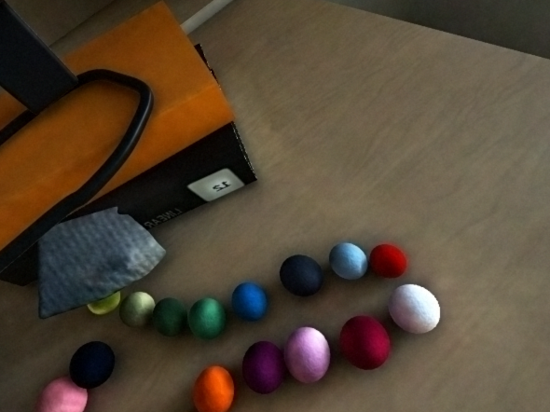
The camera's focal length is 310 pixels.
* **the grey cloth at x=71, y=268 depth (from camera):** 0.218 m.
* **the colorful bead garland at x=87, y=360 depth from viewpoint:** 0.204 m.
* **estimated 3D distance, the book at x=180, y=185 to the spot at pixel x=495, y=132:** 0.239 m.
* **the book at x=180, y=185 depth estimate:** 0.242 m.
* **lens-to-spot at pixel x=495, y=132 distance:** 0.239 m.
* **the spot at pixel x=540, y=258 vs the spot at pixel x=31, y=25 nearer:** The spot at pixel x=540, y=258.
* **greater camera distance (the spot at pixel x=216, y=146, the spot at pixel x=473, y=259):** The spot at pixel x=216, y=146.
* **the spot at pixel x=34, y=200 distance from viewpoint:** 0.229 m.
